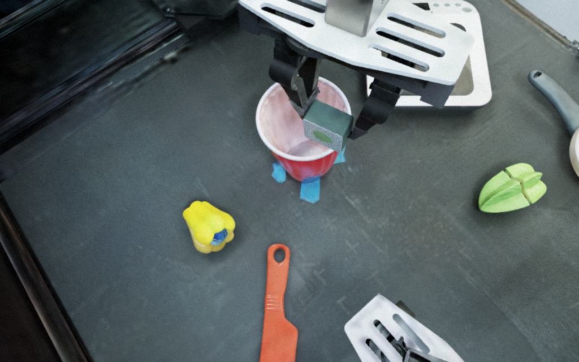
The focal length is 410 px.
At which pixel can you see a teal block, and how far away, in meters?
[326, 118], 0.338 meters

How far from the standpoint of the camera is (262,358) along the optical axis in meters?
0.45

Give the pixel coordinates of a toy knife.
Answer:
(275, 326)

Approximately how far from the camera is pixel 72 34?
63.2 cm

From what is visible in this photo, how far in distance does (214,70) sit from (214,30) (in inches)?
2.82

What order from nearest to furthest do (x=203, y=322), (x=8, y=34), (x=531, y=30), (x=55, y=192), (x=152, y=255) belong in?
(x=203, y=322), (x=152, y=255), (x=55, y=192), (x=531, y=30), (x=8, y=34)

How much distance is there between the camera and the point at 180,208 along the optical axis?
52.0cm

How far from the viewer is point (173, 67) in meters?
0.60

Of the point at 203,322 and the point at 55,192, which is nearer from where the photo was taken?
the point at 203,322

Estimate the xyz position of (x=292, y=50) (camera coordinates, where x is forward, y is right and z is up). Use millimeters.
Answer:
(283, 2, 90)

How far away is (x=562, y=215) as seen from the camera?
1.602ft

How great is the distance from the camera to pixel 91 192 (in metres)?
0.54

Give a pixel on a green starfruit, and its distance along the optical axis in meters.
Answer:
(506, 194), 0.464 meters

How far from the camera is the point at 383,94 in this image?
27.5cm

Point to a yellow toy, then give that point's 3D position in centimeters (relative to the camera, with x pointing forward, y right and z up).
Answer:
[205,216], at (46.8, -9.6, -4.1)

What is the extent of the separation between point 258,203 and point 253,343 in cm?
16.4

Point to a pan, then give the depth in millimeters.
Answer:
[566,108], 504 millimeters

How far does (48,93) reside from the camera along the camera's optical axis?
22.53 inches

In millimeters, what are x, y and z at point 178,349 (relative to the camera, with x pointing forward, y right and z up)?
(462, -124, -189)

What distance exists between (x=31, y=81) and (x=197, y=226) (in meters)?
0.37

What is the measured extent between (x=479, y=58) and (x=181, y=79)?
0.41 m

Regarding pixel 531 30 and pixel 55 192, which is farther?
pixel 531 30
